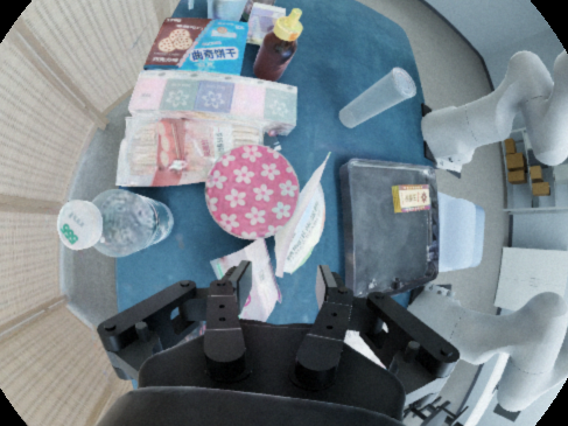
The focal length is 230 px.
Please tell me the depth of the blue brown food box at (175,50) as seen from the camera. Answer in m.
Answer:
0.276 metres
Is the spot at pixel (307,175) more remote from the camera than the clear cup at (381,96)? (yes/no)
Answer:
Yes
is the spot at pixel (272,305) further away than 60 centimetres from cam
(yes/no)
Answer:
No
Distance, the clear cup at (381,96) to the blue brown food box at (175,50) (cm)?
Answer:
34.1 centimetres
